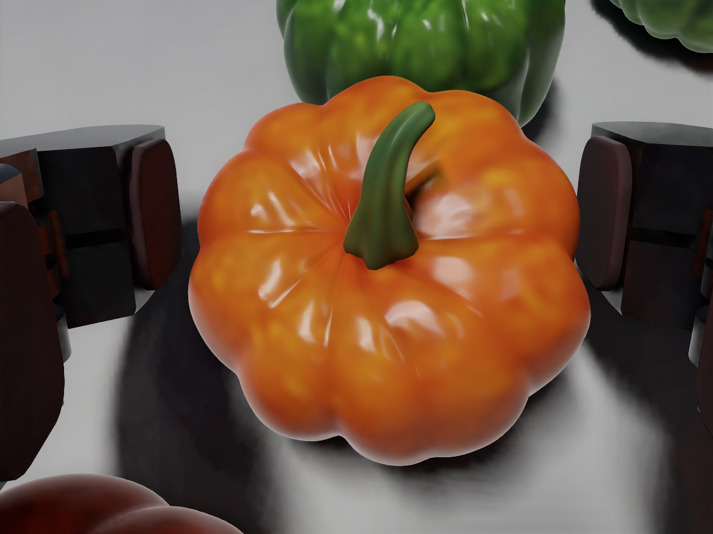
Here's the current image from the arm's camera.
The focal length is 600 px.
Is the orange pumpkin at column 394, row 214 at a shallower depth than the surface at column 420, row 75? Yes.
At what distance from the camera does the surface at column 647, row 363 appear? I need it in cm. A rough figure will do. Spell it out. Sixteen centimetres.
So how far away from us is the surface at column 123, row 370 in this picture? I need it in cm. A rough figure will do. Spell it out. Sixteen centimetres.
